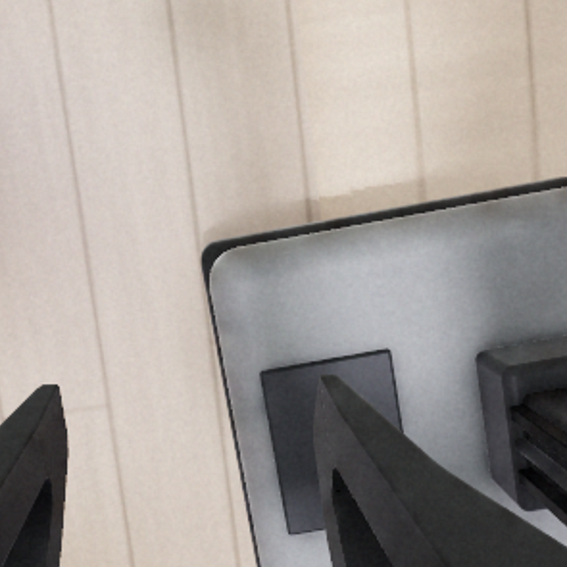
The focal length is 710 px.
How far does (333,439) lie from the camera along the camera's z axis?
10.4 centimetres

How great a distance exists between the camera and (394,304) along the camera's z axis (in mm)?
810

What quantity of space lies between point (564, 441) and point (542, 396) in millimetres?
91

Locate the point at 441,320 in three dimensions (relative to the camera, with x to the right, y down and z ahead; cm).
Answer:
(17.3, 4.1, 81.9)

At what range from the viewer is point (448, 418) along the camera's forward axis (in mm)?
836

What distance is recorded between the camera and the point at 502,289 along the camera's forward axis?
0.822 meters

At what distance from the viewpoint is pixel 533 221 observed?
32.21 inches

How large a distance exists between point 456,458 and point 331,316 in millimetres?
222

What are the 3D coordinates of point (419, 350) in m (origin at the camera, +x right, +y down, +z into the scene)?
(0.150, 0.076, 0.821)

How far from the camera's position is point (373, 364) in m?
0.810

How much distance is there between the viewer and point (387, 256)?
803mm

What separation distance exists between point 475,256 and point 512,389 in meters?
0.152

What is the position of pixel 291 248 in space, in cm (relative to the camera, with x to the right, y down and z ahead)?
(0.6, -3.9, 80.4)

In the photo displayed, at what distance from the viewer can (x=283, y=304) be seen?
2.611 feet

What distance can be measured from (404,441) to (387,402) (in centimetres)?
74.3

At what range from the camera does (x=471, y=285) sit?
817mm
